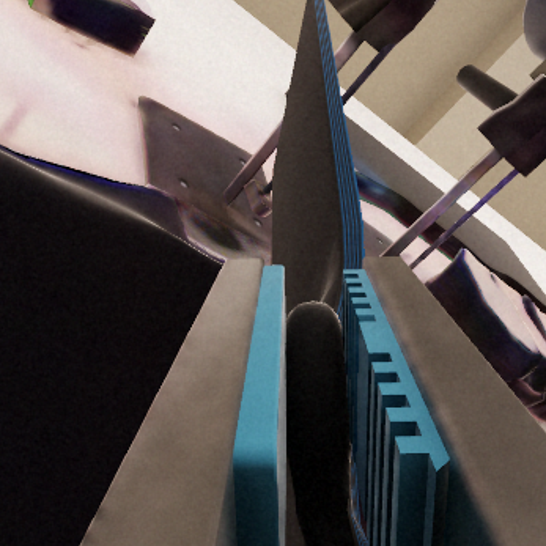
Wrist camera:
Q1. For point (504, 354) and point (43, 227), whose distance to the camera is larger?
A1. point (504, 354)

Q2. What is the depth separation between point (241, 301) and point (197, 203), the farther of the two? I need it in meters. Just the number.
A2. 0.476

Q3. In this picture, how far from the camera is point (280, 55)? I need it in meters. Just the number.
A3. 1.351

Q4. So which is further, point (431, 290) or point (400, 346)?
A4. point (431, 290)

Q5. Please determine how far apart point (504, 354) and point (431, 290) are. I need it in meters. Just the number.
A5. 0.159

